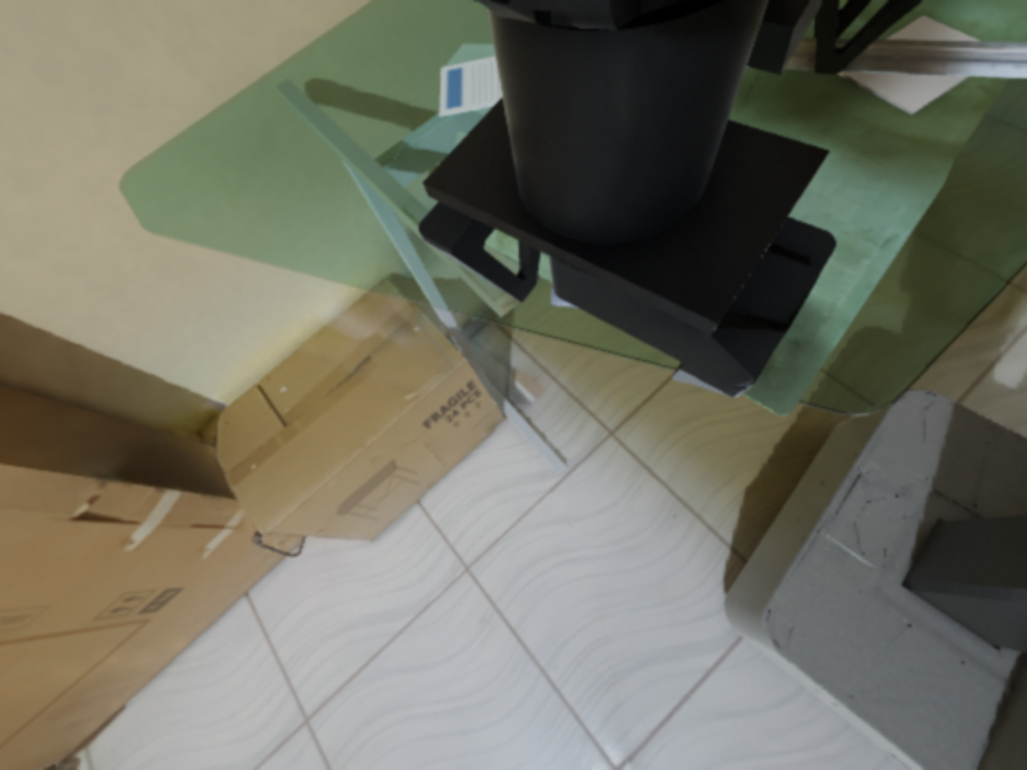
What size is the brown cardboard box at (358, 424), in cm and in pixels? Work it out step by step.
True size ≈ 42.9 cm
Edges: (248, 516), (454, 346)
Size in the image = √((454 - 248)² + (516 - 346)²) = 267 px
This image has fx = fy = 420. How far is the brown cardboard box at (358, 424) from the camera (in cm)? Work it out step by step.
Distance from the camera = focal length × true size / size in the image = 420 × 42.9 / 267 = 67.5 cm
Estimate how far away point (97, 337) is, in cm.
56.3
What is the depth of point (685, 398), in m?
1.002
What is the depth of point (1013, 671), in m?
0.561
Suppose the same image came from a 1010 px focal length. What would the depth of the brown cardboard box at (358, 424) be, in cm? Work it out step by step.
Distance from the camera = focal length × true size / size in the image = 1010 × 42.9 / 267 = 162.3 cm
